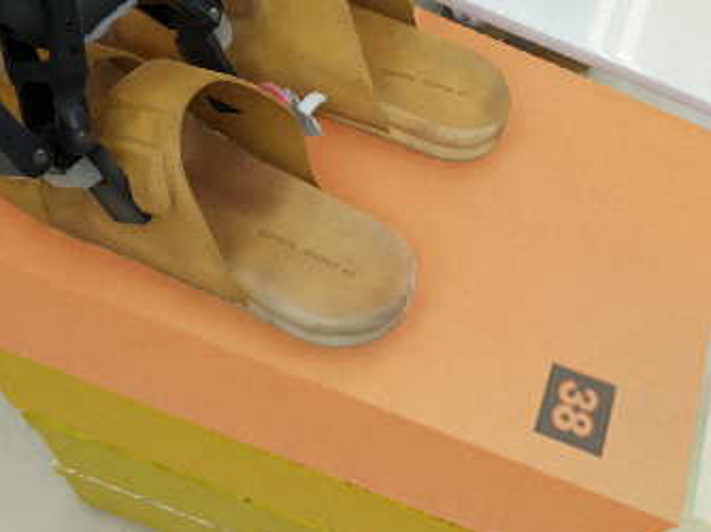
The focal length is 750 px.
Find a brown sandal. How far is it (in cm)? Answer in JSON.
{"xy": [303, 271], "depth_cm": 35.0}
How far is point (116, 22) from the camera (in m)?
0.397
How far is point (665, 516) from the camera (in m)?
0.365
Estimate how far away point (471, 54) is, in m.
0.442
